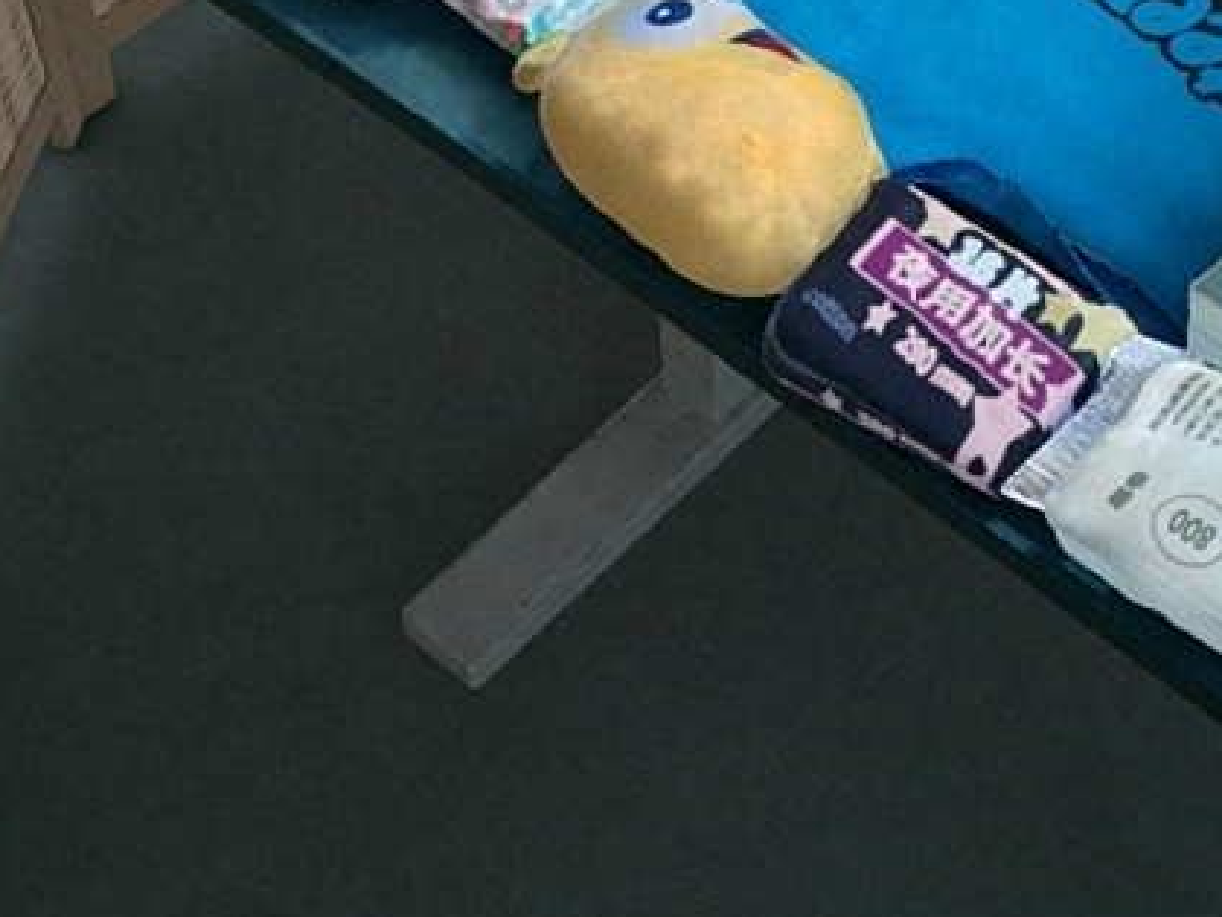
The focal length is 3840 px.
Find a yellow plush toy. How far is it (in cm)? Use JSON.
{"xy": [760, 129], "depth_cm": 167.4}
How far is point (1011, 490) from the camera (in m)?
1.64
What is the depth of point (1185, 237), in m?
1.76
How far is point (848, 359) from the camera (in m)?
1.67
